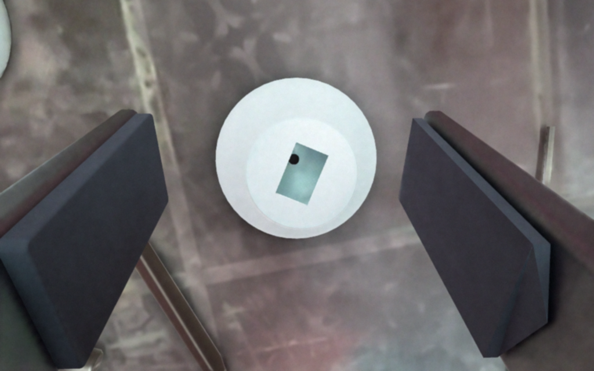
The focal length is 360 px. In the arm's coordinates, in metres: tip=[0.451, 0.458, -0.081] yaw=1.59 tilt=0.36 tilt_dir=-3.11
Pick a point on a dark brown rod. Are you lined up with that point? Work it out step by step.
Dark brown rod: at (167, 297)
Where the gripper would land: (283, 156)
Offset right in the image ≈ -0.044 m
Offset up in the image ≈ -0.056 m
Image right, in the arm's axes = (cos(yaw), sin(yaw)) = (cos(1.59), sin(1.59)) = (-0.019, 1.000)
Image up, in the arm's axes = (-sin(yaw), cos(yaw)) = (-1.000, -0.019)
Move = offset right * image right + offset up * image up = -0.044 * (-0.019, 1.000) + (-0.056) * (-1.000, -0.019) = (0.057, -0.043) m
Goal = tip + move = (0.451, 0.458) + (0.057, -0.043) = (0.508, 0.415) m
Length of the move = sqrt(0.057^2 + (-0.043)^2) = 0.071 m
Lined up (within 0.02 m)? 0.071 >= 0.02, so no
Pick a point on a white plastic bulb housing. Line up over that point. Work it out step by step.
White plastic bulb housing: at (251, 192)
Where the gripper would land: (283, 156)
Offset right in the image ≈ -0.008 m
Offset up in the image ≈ -0.009 m
Image right, in the arm's axes = (cos(yaw), sin(yaw)) = (cos(1.59), sin(1.59)) = (-0.019, 1.000)
Image up, in the arm's axes = (-sin(yaw), cos(yaw)) = (-1.000, -0.019)
Move = offset right * image right + offset up * image up = -0.008 * (-0.019, 1.000) + (-0.009) * (-1.000, -0.019) = (0.009, -0.008) m
Goal = tip + move = (0.451, 0.458) + (0.009, -0.008) = (0.460, 0.450) m
Length of the move = sqrt(0.009^2 + (-0.008)^2) = 0.012 m
Lined up before the move (within 0.02 m)? 0.012 < 0.02, so yes
